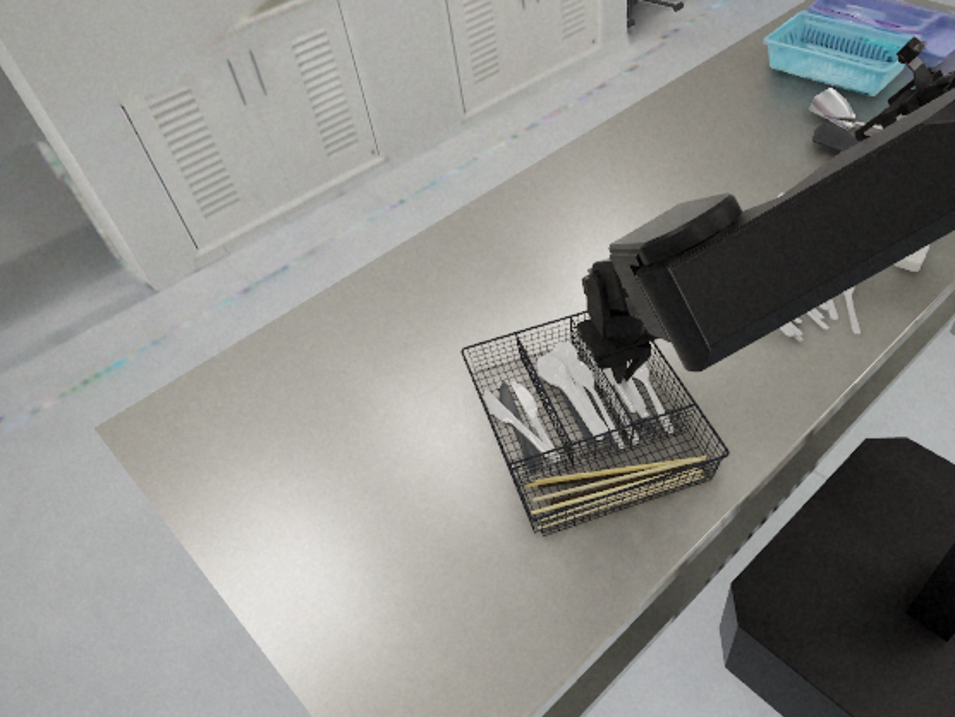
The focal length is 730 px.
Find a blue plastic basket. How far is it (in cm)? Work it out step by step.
Position in the image: (868, 62)
Endpoints: (766, 36), (903, 68)
Apparent size = √((903 − 766)² + (68 − 36)²) = 141 px
True size ≈ 29.0 cm
Distance = focal length × true size ÷ apparent size = 730 × 29.0 ÷ 141 = 150.1 cm
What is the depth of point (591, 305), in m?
0.90
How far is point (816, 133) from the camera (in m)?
1.39
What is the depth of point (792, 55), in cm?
155.3
